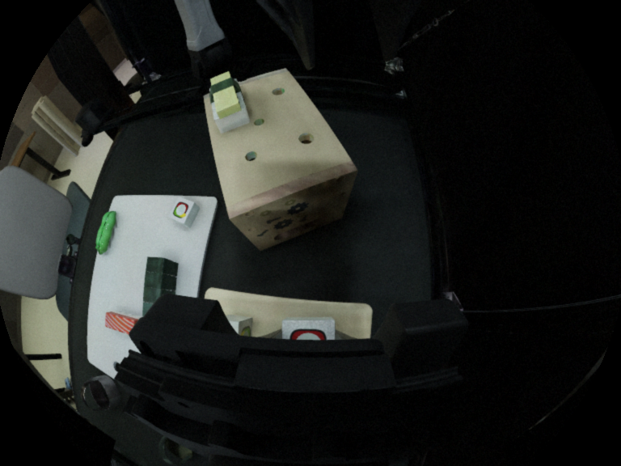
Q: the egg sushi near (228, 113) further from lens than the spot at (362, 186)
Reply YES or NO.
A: NO
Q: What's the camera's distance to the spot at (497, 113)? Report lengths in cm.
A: 15.8 cm
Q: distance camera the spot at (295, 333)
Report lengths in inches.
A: 5.4 in
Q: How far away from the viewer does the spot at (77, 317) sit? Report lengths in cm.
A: 25.8 cm
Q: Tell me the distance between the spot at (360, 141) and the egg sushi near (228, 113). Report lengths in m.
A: 0.248 m
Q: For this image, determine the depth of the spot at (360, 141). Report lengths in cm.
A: 36.4 cm
